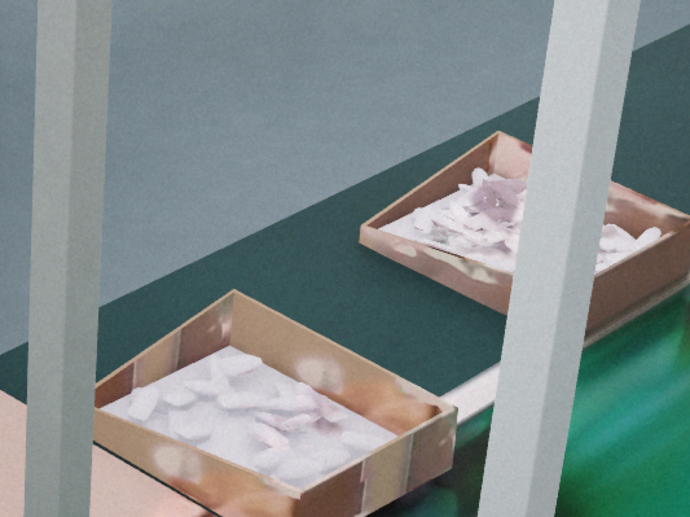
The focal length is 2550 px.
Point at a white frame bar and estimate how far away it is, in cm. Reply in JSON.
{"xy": [530, 448], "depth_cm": 166.7}
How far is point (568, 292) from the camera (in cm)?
161.3
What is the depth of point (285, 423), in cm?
238.6
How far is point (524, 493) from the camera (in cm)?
168.2
